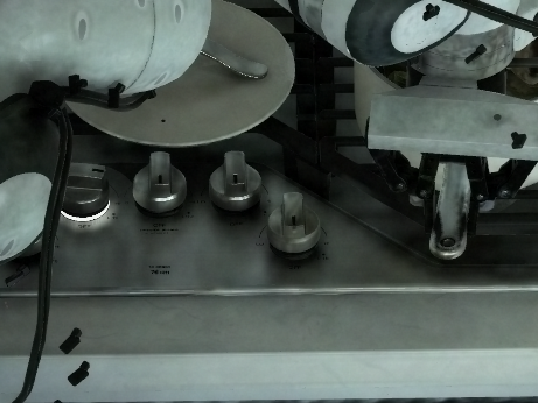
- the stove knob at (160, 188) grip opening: 0.04 metres
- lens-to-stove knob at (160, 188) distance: 3.34 metres
